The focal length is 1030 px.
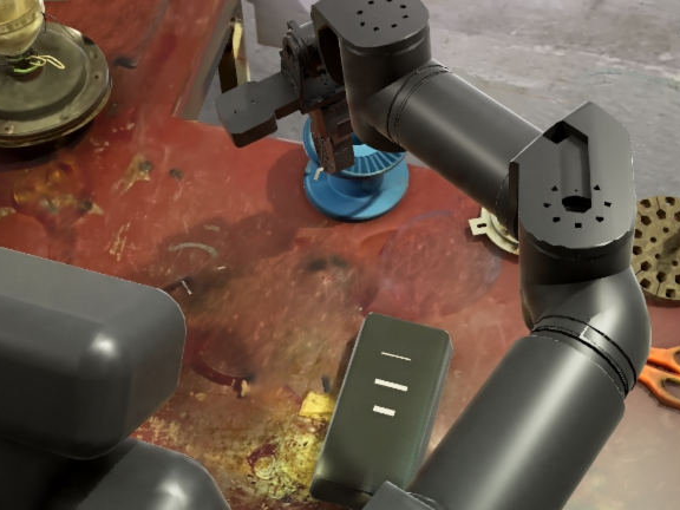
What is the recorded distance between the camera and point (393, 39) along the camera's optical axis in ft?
2.69

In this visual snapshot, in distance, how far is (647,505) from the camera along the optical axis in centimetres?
109.6

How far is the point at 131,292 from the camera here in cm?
57.3

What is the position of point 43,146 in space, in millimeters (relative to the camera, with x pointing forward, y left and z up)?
(1360, 397, 144)

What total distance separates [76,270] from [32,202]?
0.76 metres

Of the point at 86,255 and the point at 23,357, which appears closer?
the point at 23,357

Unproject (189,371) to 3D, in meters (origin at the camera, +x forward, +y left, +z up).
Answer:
(1.181, 0.174, -0.134)

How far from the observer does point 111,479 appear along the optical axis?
1.920 feet

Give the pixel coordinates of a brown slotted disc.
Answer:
[675, 256]

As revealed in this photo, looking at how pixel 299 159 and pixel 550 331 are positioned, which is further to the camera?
pixel 299 159

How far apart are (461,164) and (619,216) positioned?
0.526 feet

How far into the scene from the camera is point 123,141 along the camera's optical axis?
4.478 ft

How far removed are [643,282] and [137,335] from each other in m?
0.84

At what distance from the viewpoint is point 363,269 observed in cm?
125.5

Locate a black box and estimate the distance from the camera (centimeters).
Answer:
(340, 475), 105.4 centimeters

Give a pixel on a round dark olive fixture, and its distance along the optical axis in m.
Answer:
(52,97), 1.306 m

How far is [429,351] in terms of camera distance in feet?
3.71

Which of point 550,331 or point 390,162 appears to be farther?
point 390,162

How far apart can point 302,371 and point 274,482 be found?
13.6 centimetres

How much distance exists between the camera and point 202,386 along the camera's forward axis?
117.0cm
